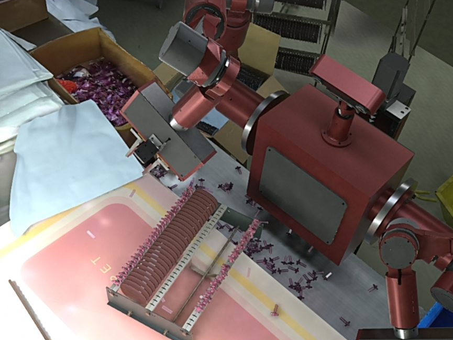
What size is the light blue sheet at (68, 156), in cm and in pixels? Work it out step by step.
Physical size ~ 28.4 cm
Edge pixels: (12, 184), (117, 132)
Size in the image = sqrt((117 - 12)**2 + (184 - 132)**2) = 117 px
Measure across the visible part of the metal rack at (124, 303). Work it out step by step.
Physical size ~ 32.4 cm
Edge pixels: (143, 324), (220, 203)
Size in the image = sqrt((220 - 143)**2 + (324 - 203)**2) = 143 px
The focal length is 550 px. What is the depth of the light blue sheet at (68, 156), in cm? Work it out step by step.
Depth = focal length * physical size / size in the image = 550 * 28.4 / 117 = 133.5 cm
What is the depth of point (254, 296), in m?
1.194
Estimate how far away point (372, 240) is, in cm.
122.3
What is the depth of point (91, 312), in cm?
112.1
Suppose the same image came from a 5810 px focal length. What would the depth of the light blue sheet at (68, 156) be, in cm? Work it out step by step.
Depth = focal length * physical size / size in the image = 5810 * 28.4 / 117 = 1410.3 cm
